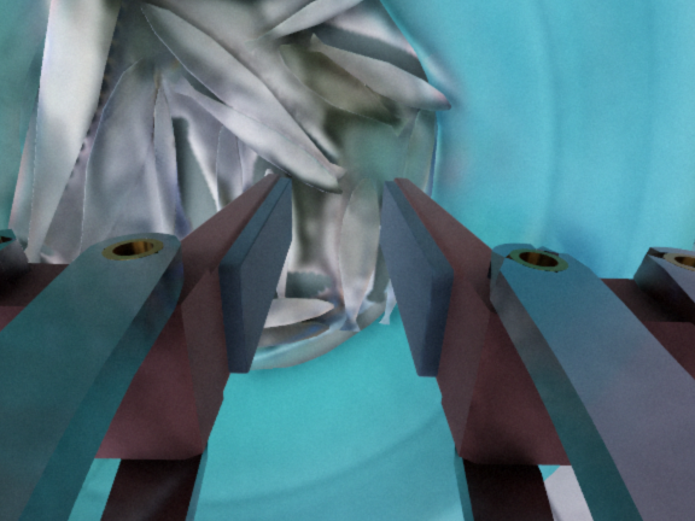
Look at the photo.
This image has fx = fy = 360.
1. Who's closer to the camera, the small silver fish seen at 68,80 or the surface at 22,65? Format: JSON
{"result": "small silver fish seen at 68,80"}
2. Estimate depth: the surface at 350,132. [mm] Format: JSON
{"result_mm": 162}
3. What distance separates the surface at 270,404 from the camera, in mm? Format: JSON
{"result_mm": 199}
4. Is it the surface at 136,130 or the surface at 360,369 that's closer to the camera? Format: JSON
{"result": "surface at 136,130"}
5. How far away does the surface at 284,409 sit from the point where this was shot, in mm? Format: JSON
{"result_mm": 196}
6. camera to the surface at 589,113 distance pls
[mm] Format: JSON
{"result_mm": 99}
